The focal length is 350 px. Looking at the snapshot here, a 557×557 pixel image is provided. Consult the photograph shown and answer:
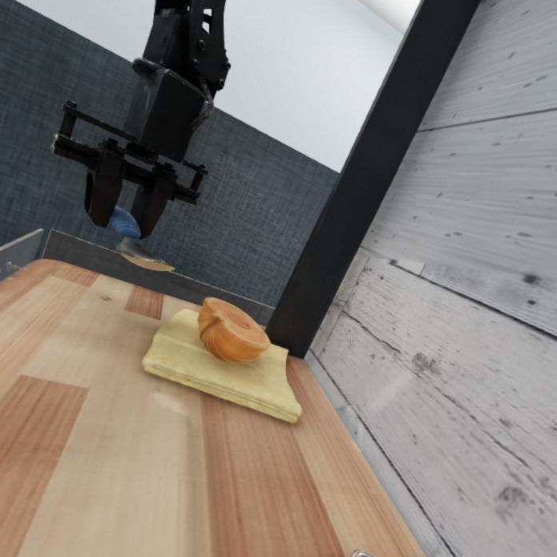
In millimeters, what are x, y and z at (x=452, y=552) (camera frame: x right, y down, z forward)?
(78, 123, 155)

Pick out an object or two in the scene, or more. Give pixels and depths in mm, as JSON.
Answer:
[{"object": "orange pumpkin", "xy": [222, 326], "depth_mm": 228}, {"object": "yellow folded cloth", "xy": [173, 363], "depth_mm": 214}, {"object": "spoon", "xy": [129, 242], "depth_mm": 224}]

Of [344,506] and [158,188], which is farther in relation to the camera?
[158,188]

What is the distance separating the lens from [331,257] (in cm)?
31.2

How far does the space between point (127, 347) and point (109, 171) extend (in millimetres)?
113

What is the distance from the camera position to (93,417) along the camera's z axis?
16.0cm

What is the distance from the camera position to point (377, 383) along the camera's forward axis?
23.4cm

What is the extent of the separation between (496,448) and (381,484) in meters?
0.077

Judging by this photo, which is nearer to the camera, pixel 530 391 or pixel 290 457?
pixel 530 391

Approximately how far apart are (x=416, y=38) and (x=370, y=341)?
0.774ft

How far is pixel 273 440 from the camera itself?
0.199m

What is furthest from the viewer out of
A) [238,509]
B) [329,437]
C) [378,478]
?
[329,437]

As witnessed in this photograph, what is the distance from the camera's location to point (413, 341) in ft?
0.716

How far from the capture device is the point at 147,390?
19.4 cm

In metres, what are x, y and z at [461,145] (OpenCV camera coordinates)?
(0.126, -0.092, 0.240)

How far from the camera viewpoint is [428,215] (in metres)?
0.246

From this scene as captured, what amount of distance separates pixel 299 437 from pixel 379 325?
0.097 meters

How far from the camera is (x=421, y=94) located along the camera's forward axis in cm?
28.7
